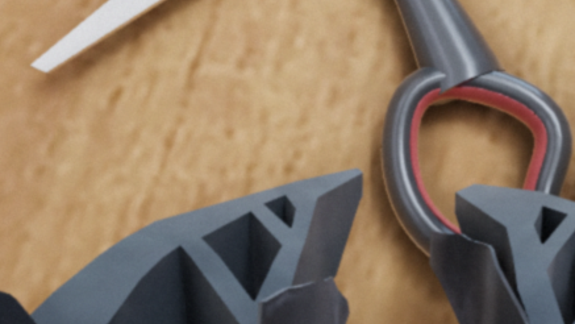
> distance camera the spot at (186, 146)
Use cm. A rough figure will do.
Approximately 15 cm.
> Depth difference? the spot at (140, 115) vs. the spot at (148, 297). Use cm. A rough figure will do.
Approximately 7 cm.
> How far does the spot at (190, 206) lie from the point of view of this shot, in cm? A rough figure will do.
Approximately 15 cm.
